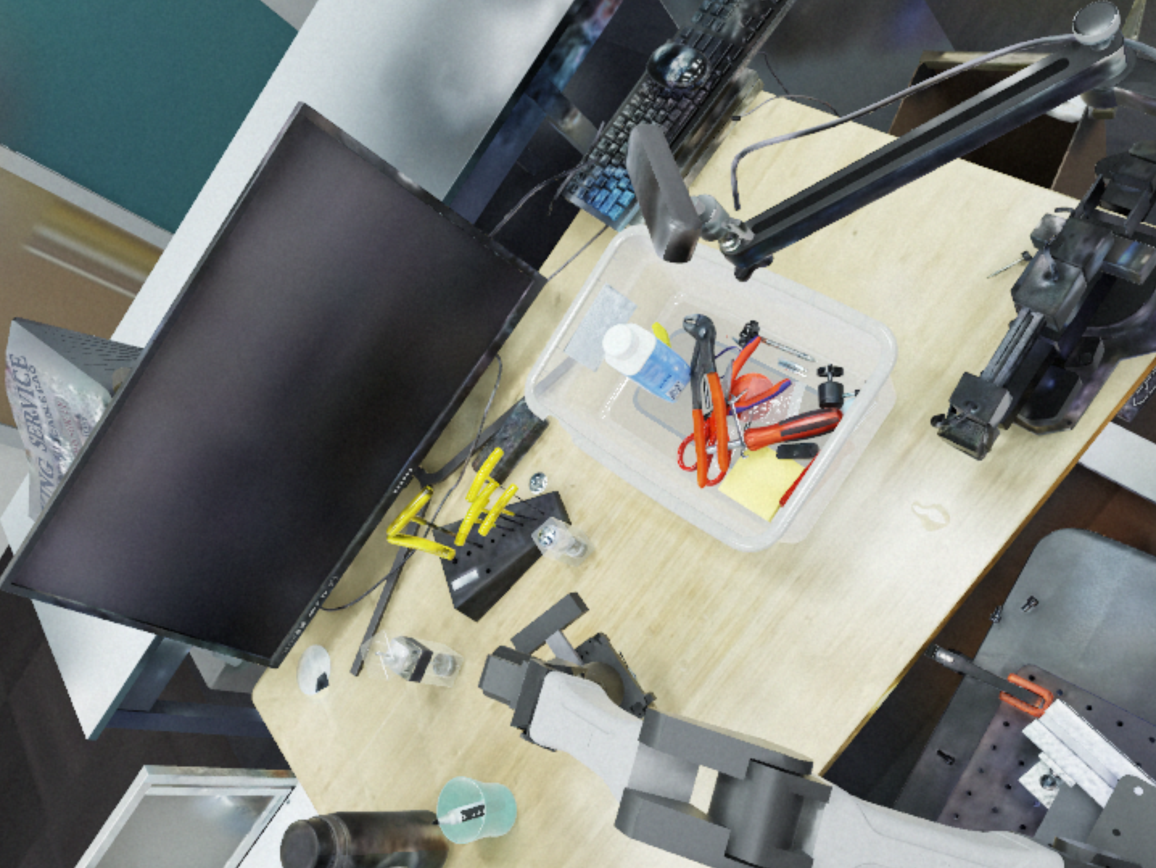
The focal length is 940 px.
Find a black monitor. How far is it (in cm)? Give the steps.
Location: (250, 500)
Edges: (159, 636), (435, 196)
Size in the image = √((435 − 159)² + (636 − 196)²) = 519 px
Real size ≈ 71.8 cm
Depth = focal length × real size ÷ size in the image = 940 × 71.8 ÷ 519 = 130.0 cm
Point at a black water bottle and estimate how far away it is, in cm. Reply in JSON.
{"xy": [369, 852], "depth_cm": 112.5}
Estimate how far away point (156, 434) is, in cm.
118.7
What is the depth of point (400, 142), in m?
1.767
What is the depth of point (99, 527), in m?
1.211
